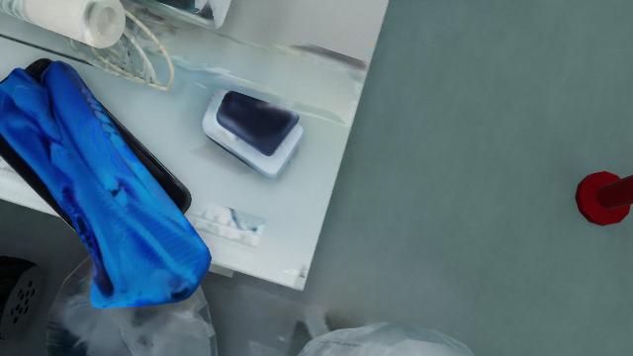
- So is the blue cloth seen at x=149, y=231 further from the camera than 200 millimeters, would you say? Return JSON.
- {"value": true}
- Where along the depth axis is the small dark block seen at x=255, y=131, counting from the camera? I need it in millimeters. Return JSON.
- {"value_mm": 415}
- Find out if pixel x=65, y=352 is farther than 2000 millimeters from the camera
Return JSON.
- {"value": false}
